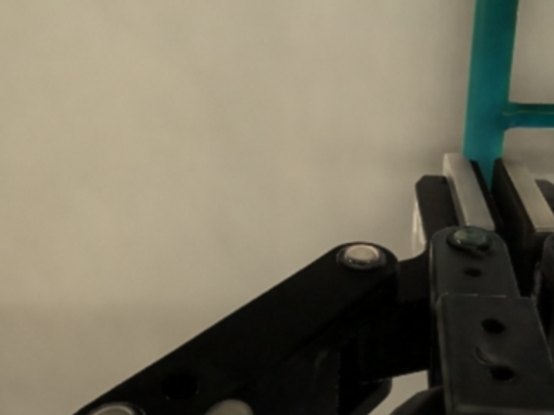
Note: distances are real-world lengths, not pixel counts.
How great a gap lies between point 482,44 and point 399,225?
6.9 centimetres

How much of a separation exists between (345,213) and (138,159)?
0.06m

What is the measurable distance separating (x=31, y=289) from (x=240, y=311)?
13.7 centimetres

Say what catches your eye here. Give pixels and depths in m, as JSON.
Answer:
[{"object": "teal hanger", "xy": [485, 138], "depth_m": 0.152}]

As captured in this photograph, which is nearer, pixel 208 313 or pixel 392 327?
pixel 392 327

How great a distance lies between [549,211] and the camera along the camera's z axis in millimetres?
134

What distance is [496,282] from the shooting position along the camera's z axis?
0.11 metres

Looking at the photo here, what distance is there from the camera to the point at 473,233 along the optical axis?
12.0 centimetres

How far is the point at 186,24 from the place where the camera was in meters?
0.18

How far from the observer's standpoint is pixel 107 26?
0.604 ft

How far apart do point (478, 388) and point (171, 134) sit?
13.1 centimetres

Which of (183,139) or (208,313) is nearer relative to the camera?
(183,139)

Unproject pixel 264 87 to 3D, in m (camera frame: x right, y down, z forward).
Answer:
(-0.003, -0.030, 0.187)

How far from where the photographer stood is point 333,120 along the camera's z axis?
7.46 inches

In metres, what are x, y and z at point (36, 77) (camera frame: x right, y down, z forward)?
(-0.061, -0.033, 0.193)

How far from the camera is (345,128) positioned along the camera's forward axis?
0.624 feet

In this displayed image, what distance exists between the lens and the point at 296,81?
18.6cm

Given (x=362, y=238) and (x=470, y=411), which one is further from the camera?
(x=362, y=238)
